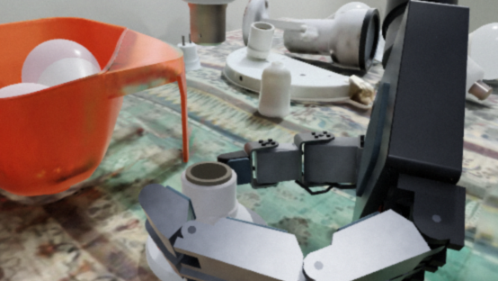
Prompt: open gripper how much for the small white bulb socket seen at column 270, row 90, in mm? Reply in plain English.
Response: It measures about 38 mm.

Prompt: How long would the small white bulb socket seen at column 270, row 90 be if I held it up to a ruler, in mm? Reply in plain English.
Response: Somewhere around 71 mm.

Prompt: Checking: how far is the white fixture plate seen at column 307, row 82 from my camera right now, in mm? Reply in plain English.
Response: Looks like 603 mm.

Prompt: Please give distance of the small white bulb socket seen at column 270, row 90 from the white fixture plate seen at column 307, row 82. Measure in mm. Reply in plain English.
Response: It comes to 92 mm.

